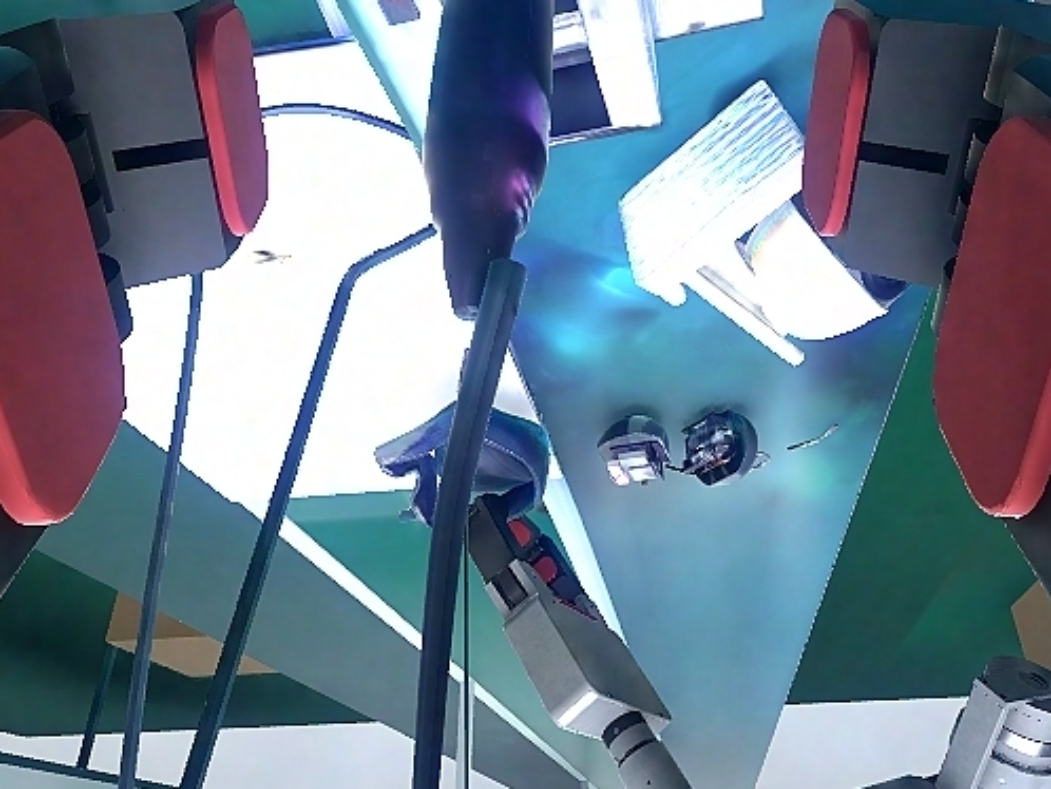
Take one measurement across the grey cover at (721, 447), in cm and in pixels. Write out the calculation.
Actual span ≈ 10.1 cm
Edge pixels: (680, 472), (755, 428)
Apparent span = sqrt((755 - 680)^2 + (472 - 428)^2) = 87 px
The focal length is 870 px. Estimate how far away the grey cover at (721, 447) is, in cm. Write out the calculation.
Depth = focal length * actual span / apparent span = 870 * 10.1 / 87 = 101.0 cm
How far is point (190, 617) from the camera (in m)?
1.74
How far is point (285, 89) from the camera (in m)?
0.60
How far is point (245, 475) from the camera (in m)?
1.14
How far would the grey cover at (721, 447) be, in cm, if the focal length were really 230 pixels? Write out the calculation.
Depth = focal length * actual span / apparent span = 230 * 10.1 / 87 = 26.7 cm
